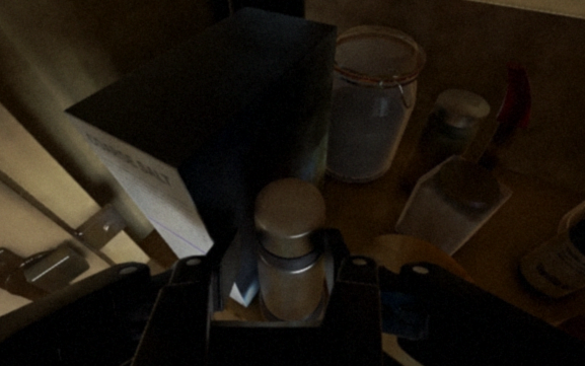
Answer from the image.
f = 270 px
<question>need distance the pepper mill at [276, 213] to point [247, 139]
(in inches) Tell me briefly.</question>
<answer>Measured point to point, the pepper mill at [276, 213] and point [247, 139] are 1.5 in apart.</answer>
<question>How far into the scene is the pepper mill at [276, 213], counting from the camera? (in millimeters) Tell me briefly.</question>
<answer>The pepper mill at [276, 213] is at a depth of 113 mm.</answer>
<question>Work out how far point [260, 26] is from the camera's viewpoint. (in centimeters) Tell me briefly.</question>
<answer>The estimated depth of point [260, 26] from the camera is 16.9 cm.</answer>
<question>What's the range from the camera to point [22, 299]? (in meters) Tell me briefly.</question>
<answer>The range from the camera to point [22, 299] is 0.169 m.</answer>
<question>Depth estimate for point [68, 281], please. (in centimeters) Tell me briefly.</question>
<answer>Point [68, 281] has a depth from the camera of 17.2 cm.</answer>
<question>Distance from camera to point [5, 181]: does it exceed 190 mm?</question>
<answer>nope</answer>
